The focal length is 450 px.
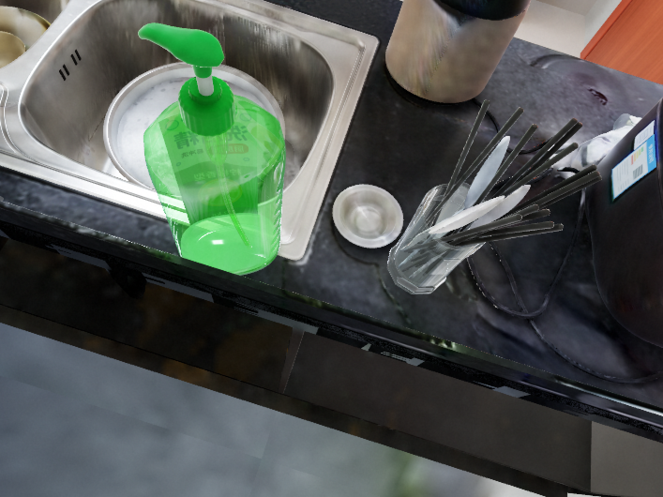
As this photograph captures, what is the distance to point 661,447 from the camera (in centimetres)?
94.8

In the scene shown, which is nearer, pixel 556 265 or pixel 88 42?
pixel 556 265

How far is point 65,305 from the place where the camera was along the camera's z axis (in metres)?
1.120

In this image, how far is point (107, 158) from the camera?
2.514ft

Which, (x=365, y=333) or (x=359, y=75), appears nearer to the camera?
(x=365, y=333)

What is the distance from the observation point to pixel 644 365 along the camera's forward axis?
0.532 metres

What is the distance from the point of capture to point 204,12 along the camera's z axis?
706 millimetres

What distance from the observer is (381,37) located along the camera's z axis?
0.704 metres

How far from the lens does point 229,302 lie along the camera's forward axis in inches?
20.68

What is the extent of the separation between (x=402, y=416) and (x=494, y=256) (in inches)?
27.11

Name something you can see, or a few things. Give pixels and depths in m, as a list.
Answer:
- green dish soap bottle (237, 192): 0.347 m
- small round saucer (363, 225): 0.549 m
- black cord (629, 381): 0.514 m
- white utensil (462, 220): 0.345 m

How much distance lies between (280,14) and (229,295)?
46.0cm

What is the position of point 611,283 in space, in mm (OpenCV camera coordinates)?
(316, 40, 510)

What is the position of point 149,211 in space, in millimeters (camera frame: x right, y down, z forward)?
(-212, -43, 525)

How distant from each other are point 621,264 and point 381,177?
29.2cm

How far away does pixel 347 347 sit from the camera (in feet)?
3.853

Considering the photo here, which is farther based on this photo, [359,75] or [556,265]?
[359,75]

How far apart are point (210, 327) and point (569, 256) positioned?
0.862 meters
